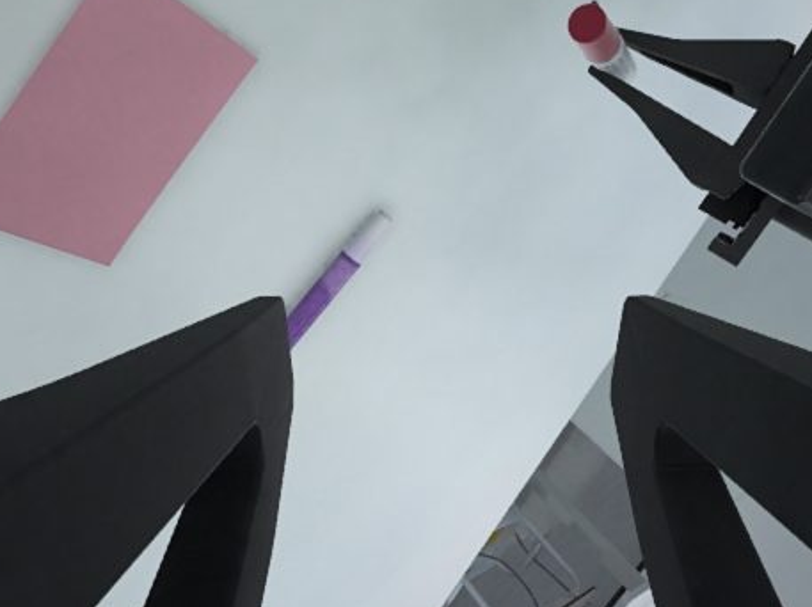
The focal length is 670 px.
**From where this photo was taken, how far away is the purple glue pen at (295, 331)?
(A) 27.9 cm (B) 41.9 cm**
(B)

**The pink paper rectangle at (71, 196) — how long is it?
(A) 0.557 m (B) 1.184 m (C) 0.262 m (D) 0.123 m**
(D)

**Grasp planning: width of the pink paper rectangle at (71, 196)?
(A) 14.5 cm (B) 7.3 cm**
(B)

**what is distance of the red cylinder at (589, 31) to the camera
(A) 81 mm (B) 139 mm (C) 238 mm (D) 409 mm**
(C)

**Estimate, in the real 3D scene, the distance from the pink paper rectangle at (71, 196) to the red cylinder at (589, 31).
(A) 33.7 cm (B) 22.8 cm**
(B)

